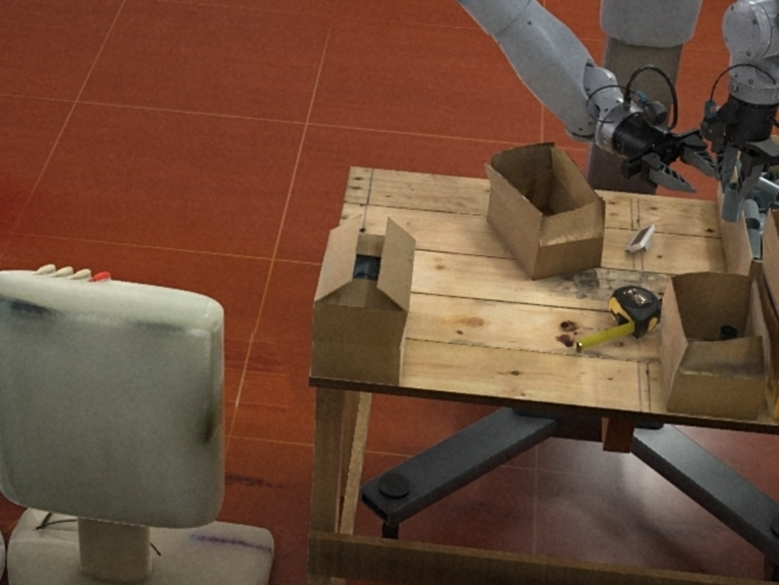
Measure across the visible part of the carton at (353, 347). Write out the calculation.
Actual size ≈ 12.6 cm
Edge pixels: (312, 343), (403, 352)
Apparent size = √((403 − 312)² + (352 − 343)²) = 91 px
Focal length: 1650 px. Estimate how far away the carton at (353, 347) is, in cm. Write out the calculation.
Distance = focal length × actual size ÷ apparent size = 1650 × 12.6 ÷ 91 = 228.5 cm
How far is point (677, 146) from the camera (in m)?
2.369
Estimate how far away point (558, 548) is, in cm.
294.5
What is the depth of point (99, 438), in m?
2.538
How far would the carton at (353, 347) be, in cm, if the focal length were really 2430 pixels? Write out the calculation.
Distance = focal length × actual size ÷ apparent size = 2430 × 12.6 ÷ 91 = 336.5 cm
